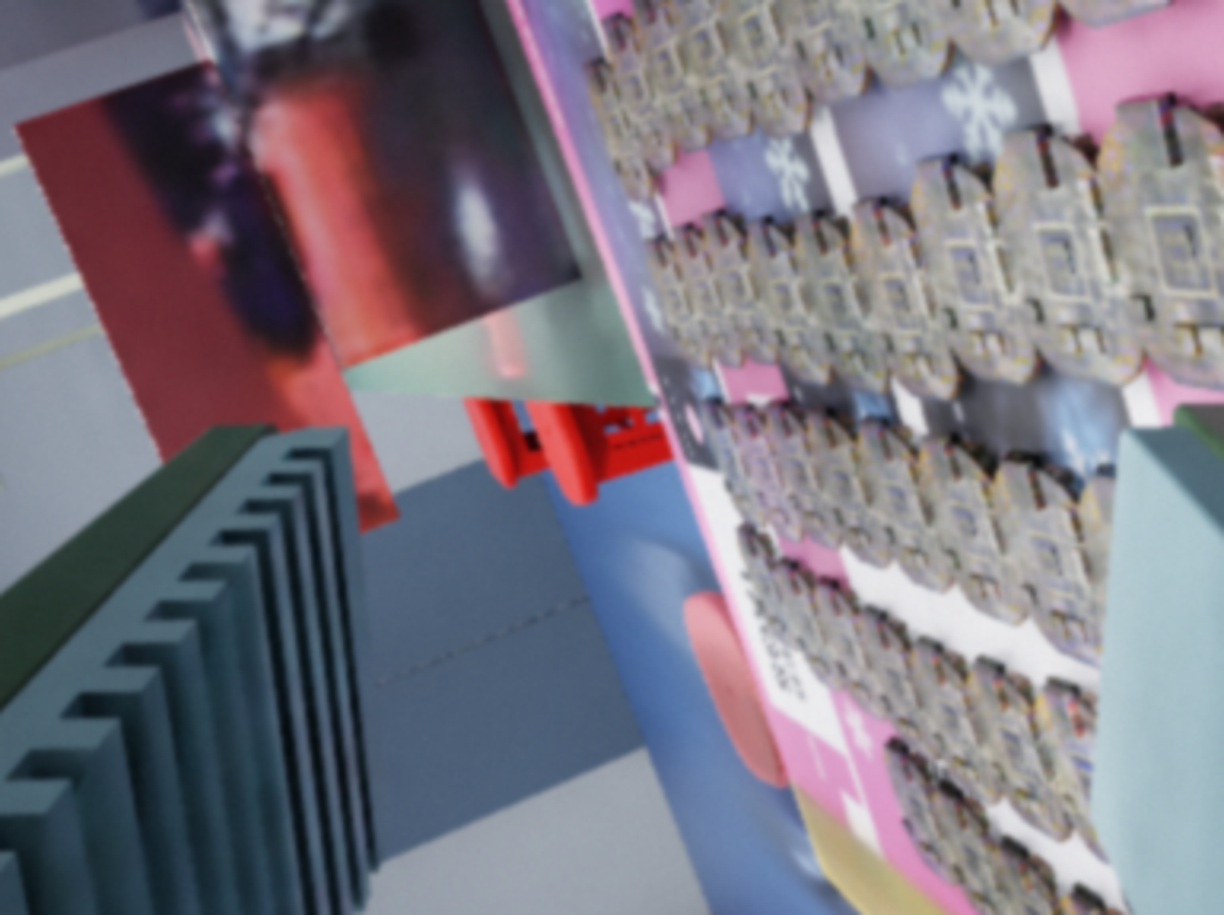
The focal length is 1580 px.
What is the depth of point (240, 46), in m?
0.969
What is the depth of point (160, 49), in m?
1.247
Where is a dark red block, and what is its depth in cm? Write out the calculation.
Pixel: (376, 157)
Edge pixels: (258, 168), (508, 73)
Apparent size = sqrt((508 - 258)^2 + (168 - 73)^2) = 267 px
Actual size: about 17.0 cm
Depth = focal length * actual size / apparent size = 1580 * 17.0 / 267 = 100.6 cm
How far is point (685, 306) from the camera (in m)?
0.658
